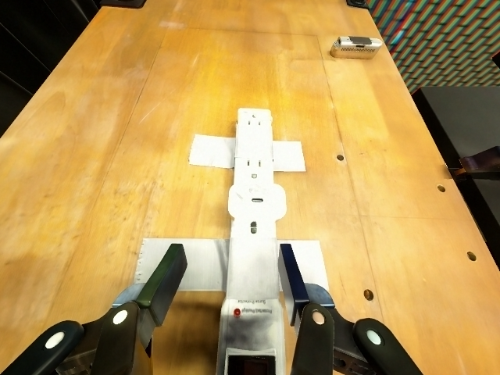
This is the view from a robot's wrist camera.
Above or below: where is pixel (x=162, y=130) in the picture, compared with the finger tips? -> above
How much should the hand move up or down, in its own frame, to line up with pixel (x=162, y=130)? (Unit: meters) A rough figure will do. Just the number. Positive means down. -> -0.07
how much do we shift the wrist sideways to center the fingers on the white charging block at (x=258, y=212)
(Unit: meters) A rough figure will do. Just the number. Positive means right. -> 0.02
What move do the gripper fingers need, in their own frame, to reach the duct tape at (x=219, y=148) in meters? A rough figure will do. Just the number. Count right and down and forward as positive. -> (-0.03, -0.05, 0.13)
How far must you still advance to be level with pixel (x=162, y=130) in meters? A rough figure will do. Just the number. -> 0.15
